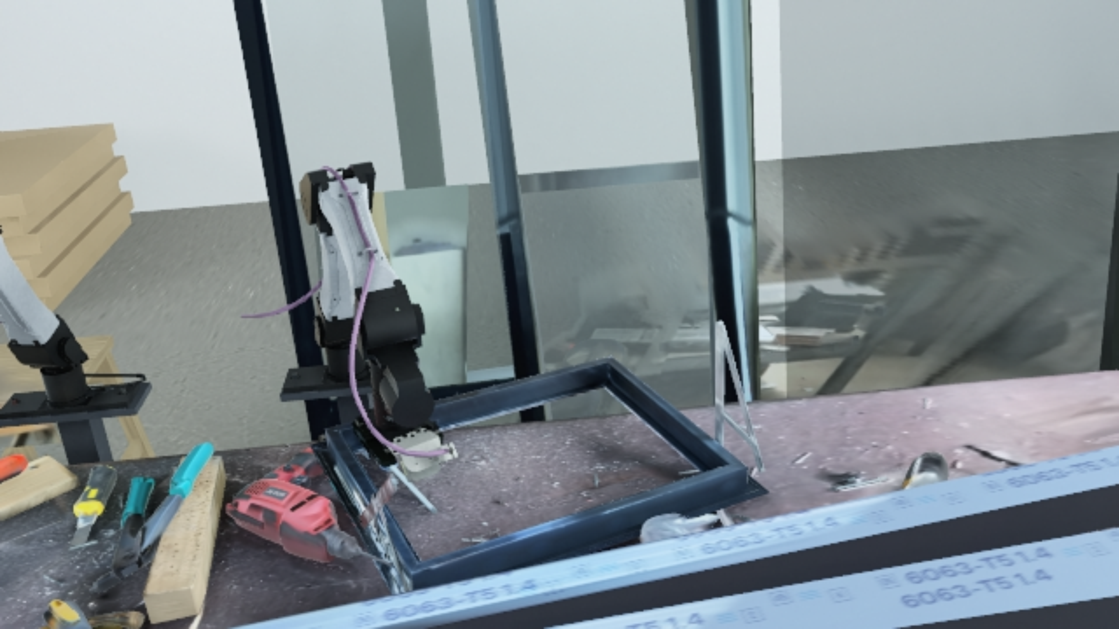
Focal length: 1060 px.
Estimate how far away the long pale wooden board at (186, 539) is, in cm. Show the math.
Actual size ≈ 6.6 cm
Edges: (162, 533), (212, 547)
Size in the image = sqrt((212 - 162)^2 + (547 - 533)^2) = 52 px
Distance from the camera = focal length * actual size / size in the image = 1060 * 6.6 / 52 = 134.5 cm
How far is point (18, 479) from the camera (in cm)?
155.5
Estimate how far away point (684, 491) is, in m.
1.379
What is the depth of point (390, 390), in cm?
135.3
